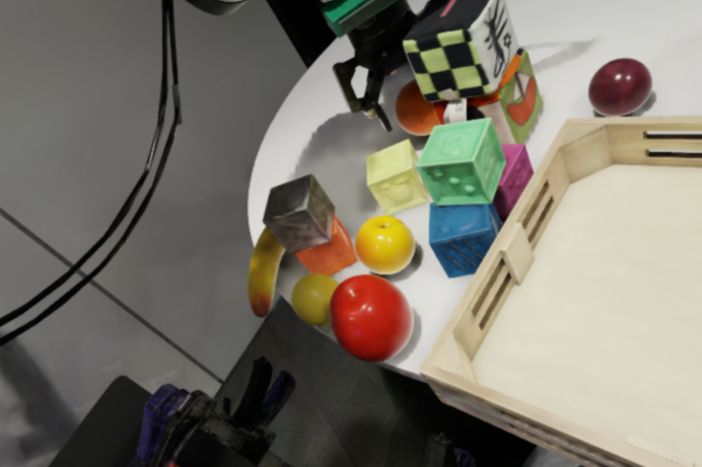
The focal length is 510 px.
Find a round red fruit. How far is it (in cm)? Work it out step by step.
Pixel: (389, 321)
Edge pixels: (371, 274), (371, 361)
Size in pixels = 361 - 274 = 87 px
True size: about 7.8 cm
Depth = focal length * true size / size in pixels = 510 * 7.8 / 87 = 45.7 cm
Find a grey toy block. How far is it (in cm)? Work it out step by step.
Pixel: (288, 205)
Edge pixels: (287, 182), (310, 247)
Size in pixels = sqrt((310 - 287)^2 + (247 - 182)^2) = 69 px
True size: about 7.5 cm
Depth = focal length * true size / size in pixels = 510 * 7.5 / 69 = 55.4 cm
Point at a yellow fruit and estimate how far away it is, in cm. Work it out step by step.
Pixel: (394, 239)
Edge pixels: (355, 245), (414, 245)
Size in pixels = 414 - 355 = 59 px
True size: about 5.9 cm
Depth = focal length * true size / size in pixels = 510 * 5.9 / 59 = 51.0 cm
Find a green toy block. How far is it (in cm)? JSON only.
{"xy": [472, 154], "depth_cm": 42.6}
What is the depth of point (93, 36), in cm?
122.5
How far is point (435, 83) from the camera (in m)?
0.522
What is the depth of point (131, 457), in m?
0.548
